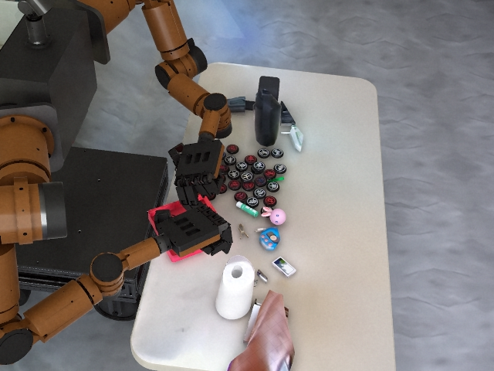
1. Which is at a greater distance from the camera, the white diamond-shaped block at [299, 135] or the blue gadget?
The white diamond-shaped block
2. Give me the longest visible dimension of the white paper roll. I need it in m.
0.18 m
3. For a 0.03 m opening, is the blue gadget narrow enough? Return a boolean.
False
